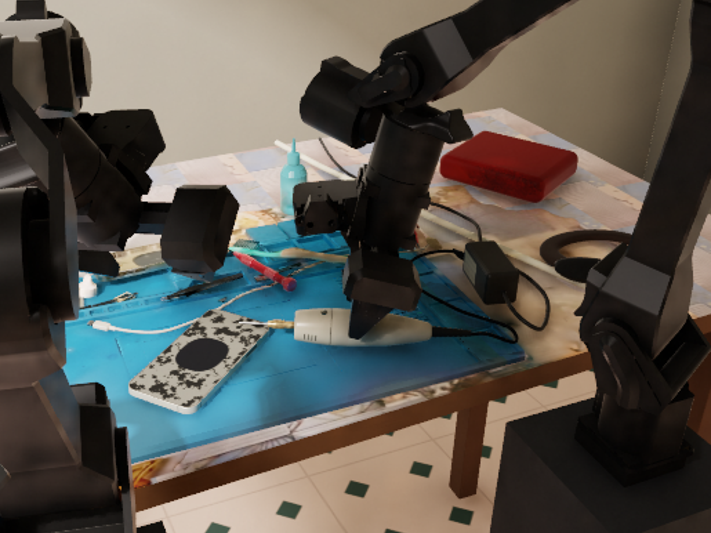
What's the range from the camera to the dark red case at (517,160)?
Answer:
1154 mm.
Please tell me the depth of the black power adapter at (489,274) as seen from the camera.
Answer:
The black power adapter at (489,274) sits about 888 mm away.
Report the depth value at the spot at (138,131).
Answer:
613 mm from the camera.
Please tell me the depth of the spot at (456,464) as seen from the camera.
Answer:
I'd estimate 1695 mm.
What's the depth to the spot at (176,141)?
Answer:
Looks like 2226 mm.
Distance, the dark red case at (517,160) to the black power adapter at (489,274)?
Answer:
Roughly 314 mm.
